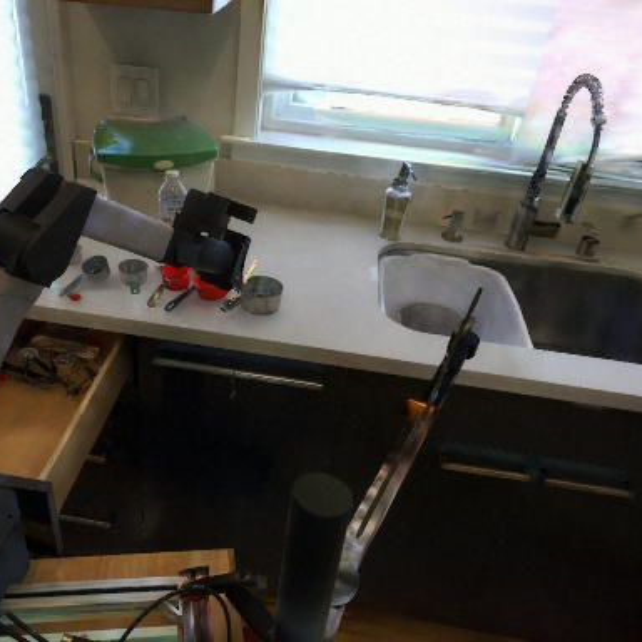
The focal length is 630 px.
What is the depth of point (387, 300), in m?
1.58
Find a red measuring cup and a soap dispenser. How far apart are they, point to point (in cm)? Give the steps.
Red measuring cup: at (178, 276), depth ≈ 132.1 cm
Soap dispenser: at (395, 206), depth ≈ 149.4 cm
Gap across the image ≈ 52.9 cm
Depth gap = 149.4 - 132.1 = 17.3 cm
Distance = sqrt(gap across the image^2 + depth gap^2) = sqrt(52.9^2 + 17.3^2) = 55.7 cm
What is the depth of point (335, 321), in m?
1.23
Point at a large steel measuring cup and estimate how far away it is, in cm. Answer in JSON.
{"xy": [259, 300], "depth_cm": 120.5}
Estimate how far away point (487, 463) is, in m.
1.27
